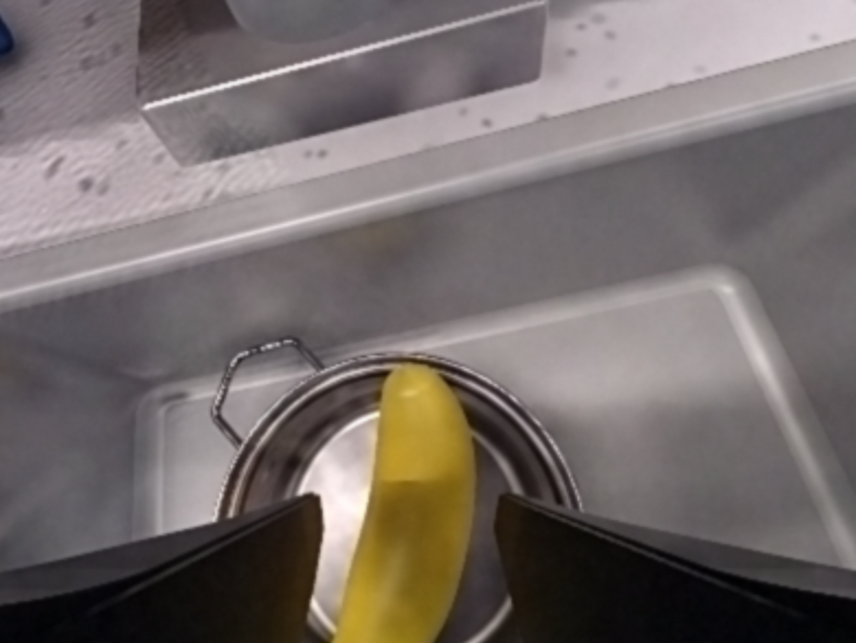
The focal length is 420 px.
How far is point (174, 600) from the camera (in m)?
0.04
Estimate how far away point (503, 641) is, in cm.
12.1
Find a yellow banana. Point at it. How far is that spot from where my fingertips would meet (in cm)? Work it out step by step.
Where the fingertips would meet: at (409, 513), depth: about 9.5 cm
Yellow banana: at (385, 635), depth: about 10.3 cm
Ahead = object depth - fingertip depth = 10.3 - 9.5 = 0.8 cm
Right of the fingertips: about -0.6 cm
Down from the fingertips: about 3.3 cm
Total distance = sqrt(ahead^2 + right^2 + down^2) = sqrt(0.8^2 + (-0.6)^2 + 3.3^2) = 3.4 cm
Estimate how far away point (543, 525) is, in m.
0.07
